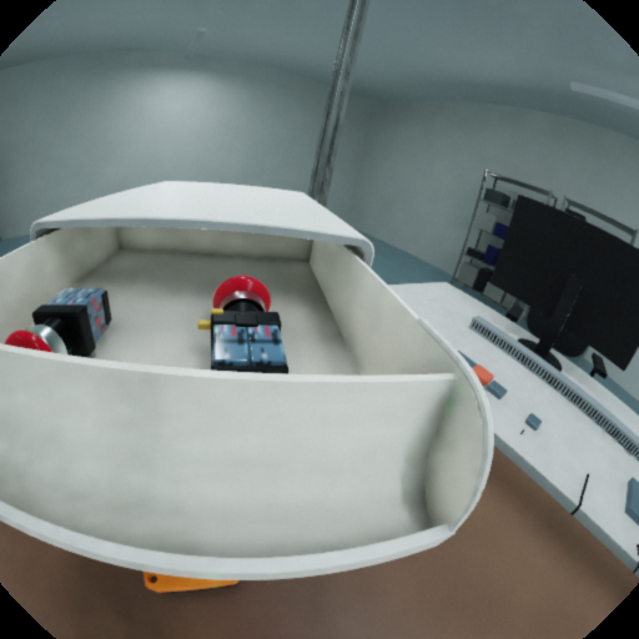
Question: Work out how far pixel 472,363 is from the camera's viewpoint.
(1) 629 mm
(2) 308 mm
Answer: (1) 629 mm

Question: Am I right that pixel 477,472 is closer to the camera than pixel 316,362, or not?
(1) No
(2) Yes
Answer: (2) Yes

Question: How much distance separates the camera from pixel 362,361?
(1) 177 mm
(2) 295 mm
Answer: (1) 177 mm

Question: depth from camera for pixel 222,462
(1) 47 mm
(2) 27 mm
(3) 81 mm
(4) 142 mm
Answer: (3) 81 mm

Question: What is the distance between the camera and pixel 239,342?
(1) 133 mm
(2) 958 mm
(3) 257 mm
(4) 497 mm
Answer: (1) 133 mm

